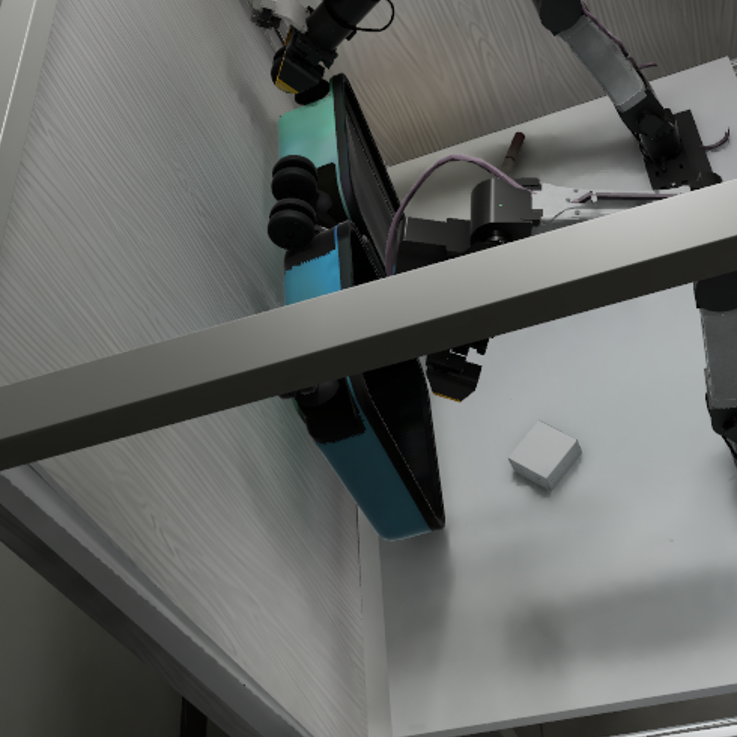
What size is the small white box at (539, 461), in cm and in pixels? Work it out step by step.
Real span ≈ 8.3 cm
Opposite edges: (526, 478), (563, 431)
Span in the image = sqrt((563 - 526)^2 + (478 - 431)^2) = 60 px
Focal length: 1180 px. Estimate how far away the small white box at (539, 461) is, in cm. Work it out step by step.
Depth = focal length * real span / span in the image = 1180 * 8.3 / 60 = 163.2 cm
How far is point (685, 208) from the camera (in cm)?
73.5
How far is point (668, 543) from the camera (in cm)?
153.5
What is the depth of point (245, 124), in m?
1.762
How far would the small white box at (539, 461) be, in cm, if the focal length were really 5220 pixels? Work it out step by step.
Depth = focal length * real span / span in the image = 5220 * 8.3 / 60 = 722.1 cm
